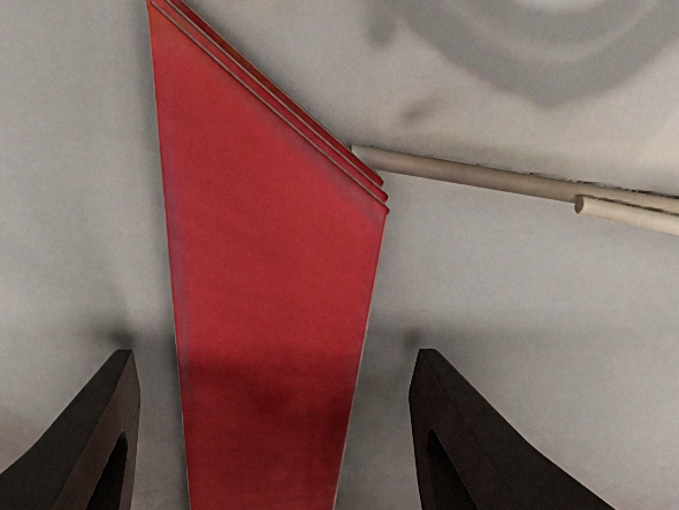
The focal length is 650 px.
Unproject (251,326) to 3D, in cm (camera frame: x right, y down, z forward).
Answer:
(-1.5, 1.2, 10.9)

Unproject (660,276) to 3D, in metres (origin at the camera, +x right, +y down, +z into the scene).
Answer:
(0.058, 0.004, 0.127)

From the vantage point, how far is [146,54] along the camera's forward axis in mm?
91

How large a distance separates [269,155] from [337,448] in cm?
6.8

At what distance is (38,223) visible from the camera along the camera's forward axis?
0.106 metres

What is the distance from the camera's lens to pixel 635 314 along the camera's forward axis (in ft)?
0.436

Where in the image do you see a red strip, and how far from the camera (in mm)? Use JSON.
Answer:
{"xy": [259, 303], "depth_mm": 106}

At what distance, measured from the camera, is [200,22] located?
85mm

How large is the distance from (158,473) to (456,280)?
0.086 metres

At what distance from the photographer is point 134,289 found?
11.6cm

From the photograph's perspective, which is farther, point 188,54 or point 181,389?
point 181,389

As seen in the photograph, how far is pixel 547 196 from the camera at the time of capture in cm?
10.9

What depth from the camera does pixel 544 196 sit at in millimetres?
109

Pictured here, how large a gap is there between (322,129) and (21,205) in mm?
52

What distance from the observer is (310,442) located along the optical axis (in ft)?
0.424

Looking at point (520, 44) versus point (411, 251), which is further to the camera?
point (411, 251)

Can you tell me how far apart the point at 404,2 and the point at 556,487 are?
66 millimetres

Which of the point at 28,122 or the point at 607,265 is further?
the point at 607,265
